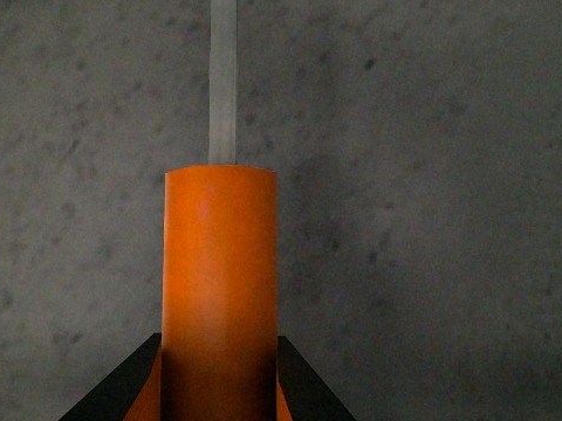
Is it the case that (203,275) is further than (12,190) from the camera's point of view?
No

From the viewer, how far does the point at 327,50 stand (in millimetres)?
165

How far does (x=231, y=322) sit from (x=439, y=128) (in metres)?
0.102

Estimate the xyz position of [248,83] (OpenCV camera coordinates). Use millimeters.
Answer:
(-9, -37, 163)

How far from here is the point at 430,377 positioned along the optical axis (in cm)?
15.2

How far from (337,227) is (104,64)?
8.3cm

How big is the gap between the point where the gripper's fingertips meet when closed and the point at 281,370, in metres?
0.018

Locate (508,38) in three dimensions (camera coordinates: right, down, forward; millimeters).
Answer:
(67, -51, 167)

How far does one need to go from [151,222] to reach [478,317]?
9.5 centimetres

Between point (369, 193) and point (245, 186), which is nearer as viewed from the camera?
point (245, 186)

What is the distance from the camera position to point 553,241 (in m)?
0.159

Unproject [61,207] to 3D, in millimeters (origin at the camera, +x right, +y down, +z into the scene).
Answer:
(-62, -1, 156)

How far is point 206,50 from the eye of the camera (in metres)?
0.164

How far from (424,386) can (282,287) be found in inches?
1.84

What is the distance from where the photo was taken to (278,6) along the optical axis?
167 mm

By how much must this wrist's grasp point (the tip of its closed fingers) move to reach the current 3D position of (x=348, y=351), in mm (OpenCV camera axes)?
(29, 11, 56)

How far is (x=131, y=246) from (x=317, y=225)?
0.053 meters

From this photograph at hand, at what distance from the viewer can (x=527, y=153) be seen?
0.532 feet

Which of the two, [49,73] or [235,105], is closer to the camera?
[235,105]

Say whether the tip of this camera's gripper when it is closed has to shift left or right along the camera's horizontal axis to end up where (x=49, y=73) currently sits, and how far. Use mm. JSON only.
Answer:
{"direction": "left", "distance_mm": 58}

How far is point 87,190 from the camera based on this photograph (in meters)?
0.157

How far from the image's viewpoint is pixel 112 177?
0.158 metres

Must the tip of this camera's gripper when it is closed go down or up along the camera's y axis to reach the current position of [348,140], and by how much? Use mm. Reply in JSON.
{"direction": "up", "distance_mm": 48}

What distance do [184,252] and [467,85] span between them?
0.368ft

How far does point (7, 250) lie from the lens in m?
0.154
